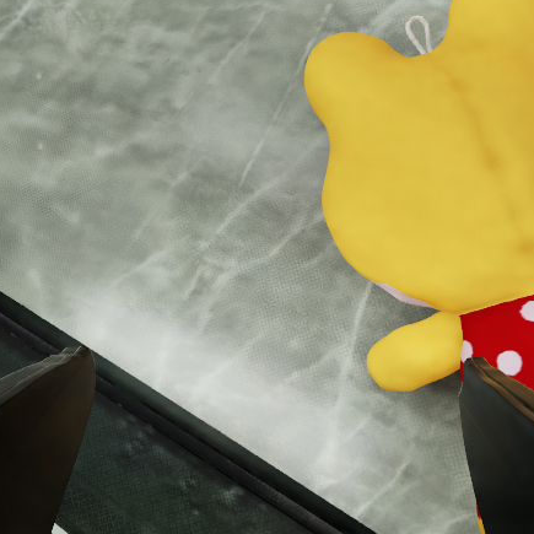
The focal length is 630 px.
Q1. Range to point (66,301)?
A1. Approx. 33.2 cm

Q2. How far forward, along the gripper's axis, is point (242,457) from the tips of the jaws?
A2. Approx. 7.9 cm

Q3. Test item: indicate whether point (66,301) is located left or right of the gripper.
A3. Left

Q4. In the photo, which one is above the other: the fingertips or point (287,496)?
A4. The fingertips

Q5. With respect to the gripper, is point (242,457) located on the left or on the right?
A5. Left

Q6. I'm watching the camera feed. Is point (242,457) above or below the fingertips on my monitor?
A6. Below

